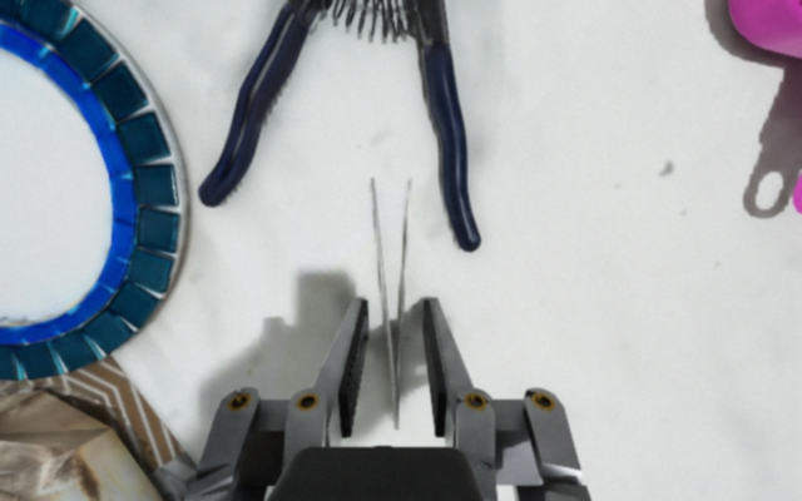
- Fingertips to the blue handled tile nippers @ 451,110: how far?
- roughly 4.1 inches
- Fingertips to pixel 441,64: how far?
- roughly 4.8 inches
- Fingertips to pixel 211,189: how far?
- roughly 4.3 inches
- Fingertips to pixel 87,45: how far?
- roughly 7.5 inches
